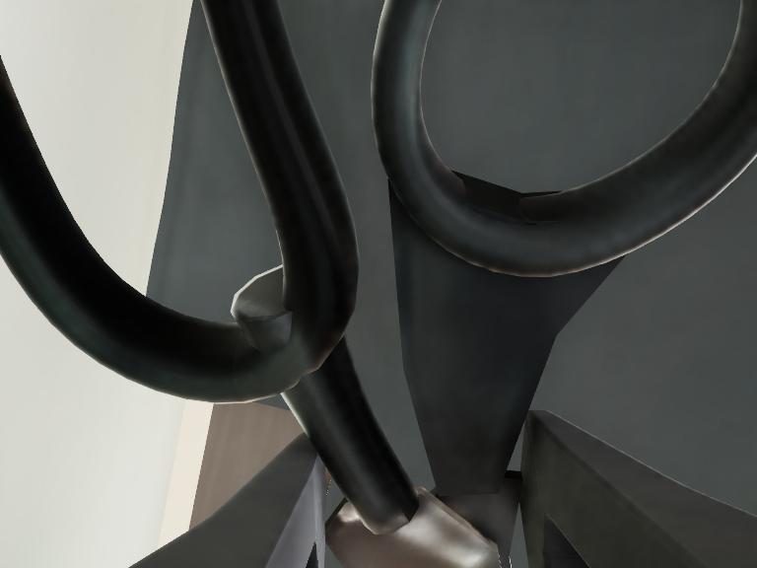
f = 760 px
Determine the vertical component, in the gripper camera image, of the point at <234, 120>'s offset from the gripper's pointing line.
Up by 3.2 cm
What left/right and up/down correction puts the point at <675, 273> dead ahead of the jaws?
Right by 5.6 cm, up by 0.1 cm
sideways offset the point at <234, 120> vs gripper
Left by 3.4 cm
Is the point at <734, 313> less than 4 cm from the gripper's fingertips? Answer yes or no.
No
